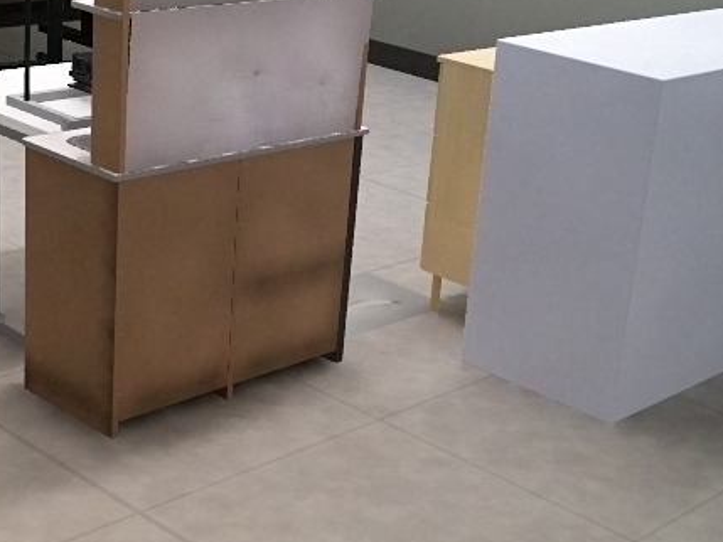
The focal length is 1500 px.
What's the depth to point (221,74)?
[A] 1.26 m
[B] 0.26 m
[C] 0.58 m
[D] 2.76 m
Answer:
D
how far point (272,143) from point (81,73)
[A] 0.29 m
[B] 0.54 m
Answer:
B
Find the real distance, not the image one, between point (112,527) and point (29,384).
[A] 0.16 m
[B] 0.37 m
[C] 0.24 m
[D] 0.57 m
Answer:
D
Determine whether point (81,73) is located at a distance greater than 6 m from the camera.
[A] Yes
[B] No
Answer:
B
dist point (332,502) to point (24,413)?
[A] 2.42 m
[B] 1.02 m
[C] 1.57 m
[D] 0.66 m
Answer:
D
